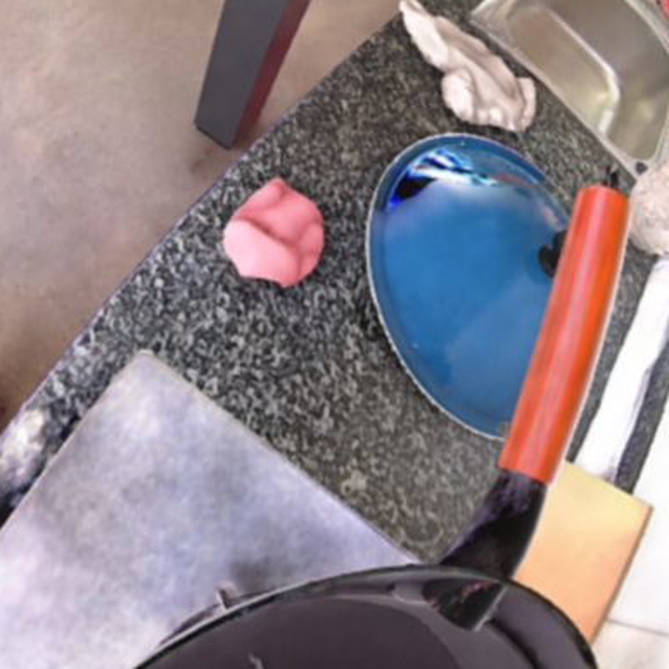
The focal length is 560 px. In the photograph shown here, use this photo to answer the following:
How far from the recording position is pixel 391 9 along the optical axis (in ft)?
5.432

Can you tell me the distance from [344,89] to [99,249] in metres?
0.803

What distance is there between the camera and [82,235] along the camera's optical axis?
3.767ft

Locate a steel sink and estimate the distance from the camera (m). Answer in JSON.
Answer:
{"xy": [567, 31], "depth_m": 0.992}

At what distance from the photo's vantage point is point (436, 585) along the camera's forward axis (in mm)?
223

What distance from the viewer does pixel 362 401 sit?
47.9 cm

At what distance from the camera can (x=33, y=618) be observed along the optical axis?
0.272 meters

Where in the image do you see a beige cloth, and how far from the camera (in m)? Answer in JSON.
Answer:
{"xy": [455, 54], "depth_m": 0.589}

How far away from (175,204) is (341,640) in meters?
1.142

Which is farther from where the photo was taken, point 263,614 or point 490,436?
point 490,436

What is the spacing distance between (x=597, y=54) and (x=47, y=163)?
4.045 ft

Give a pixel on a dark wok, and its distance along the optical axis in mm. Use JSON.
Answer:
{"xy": [590, 267], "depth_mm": 249}

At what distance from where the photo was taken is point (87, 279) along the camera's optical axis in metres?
1.132

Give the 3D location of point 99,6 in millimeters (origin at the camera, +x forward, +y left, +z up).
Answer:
(1299, 617, 949)

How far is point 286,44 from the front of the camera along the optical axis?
1035 millimetres

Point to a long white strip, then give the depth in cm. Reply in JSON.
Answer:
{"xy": [619, 426], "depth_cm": 55.5}

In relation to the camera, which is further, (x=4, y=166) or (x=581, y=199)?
(x=4, y=166)

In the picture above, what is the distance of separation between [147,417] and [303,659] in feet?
0.558

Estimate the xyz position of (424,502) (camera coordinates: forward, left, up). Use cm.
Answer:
(47.9, -8.2, -14.7)

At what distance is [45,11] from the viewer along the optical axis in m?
1.242

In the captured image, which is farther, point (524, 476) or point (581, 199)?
point (581, 199)
